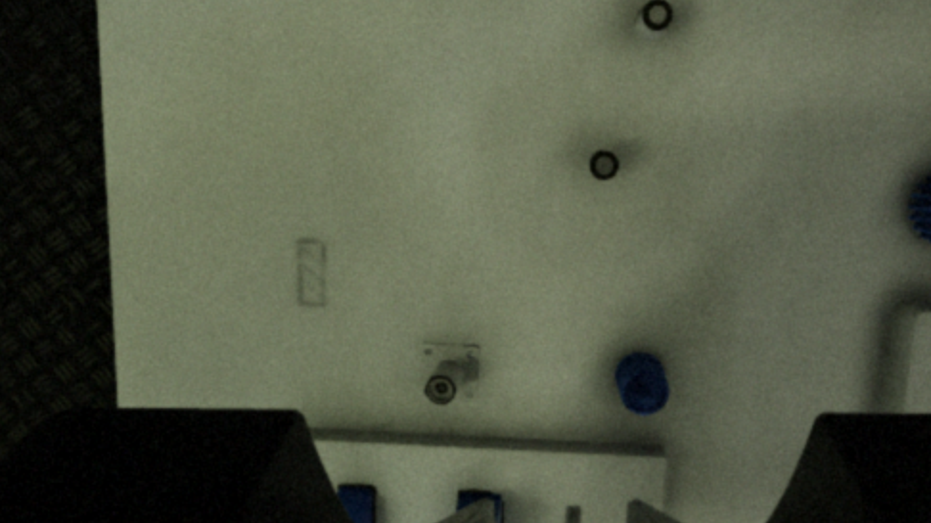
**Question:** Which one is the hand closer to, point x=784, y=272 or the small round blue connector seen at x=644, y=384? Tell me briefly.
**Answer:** the small round blue connector seen at x=644, y=384

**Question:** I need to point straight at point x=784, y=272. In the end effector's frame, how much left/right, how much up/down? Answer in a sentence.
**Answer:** It's 6.5 cm right and 2.4 cm up.

